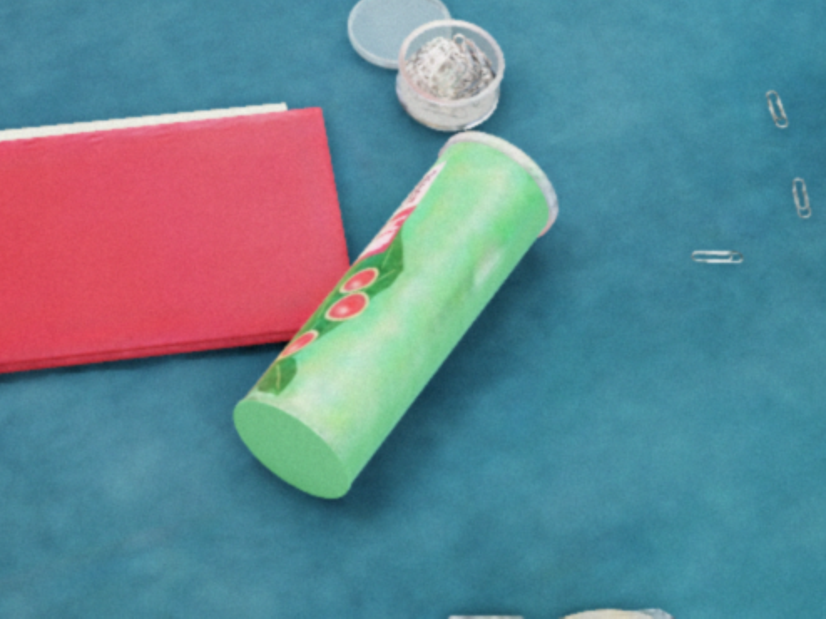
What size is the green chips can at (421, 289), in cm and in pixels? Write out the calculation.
Physical size ≈ 20.4 cm
Opposite edges: (272, 471), (522, 167)
Size in pixels = √((522 - 272)² + (471 - 167)²) = 394 px
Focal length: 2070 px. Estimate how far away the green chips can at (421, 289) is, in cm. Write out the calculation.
Depth = focal length · physical size / size in pixels = 2070 · 20.4 / 394 = 107.2 cm
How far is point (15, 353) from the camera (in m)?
1.08
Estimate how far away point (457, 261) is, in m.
1.05
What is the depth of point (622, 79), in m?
1.20
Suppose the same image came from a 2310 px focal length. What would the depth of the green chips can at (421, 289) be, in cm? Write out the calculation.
Depth = focal length · physical size / size in pixels = 2310 · 20.4 / 394 = 119.6 cm
